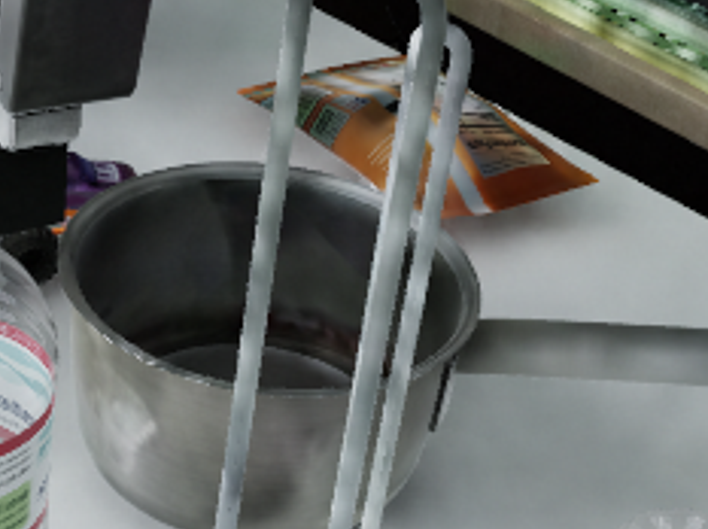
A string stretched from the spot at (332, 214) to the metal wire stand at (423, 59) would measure 31.7cm.
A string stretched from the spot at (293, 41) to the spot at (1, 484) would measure 14.1cm.
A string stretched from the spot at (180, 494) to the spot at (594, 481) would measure 17.5cm.
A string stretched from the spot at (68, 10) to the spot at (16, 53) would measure 1.3cm.
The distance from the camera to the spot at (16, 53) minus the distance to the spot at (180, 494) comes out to -25.4cm.
